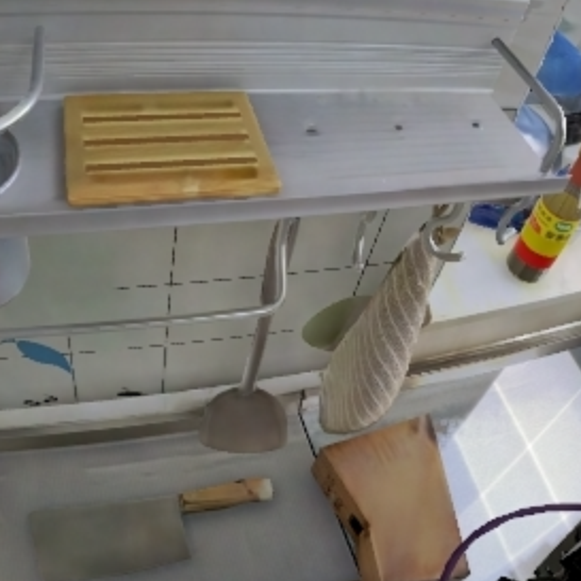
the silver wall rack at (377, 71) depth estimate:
48.1cm
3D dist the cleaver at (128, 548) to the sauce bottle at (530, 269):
60.8cm
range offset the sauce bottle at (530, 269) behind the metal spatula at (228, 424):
11.7cm
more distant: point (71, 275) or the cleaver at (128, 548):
the cleaver at (128, 548)
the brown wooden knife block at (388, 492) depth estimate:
75.6cm
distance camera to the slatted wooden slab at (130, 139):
39.8cm
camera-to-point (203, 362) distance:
74.2cm
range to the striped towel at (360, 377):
69.0cm
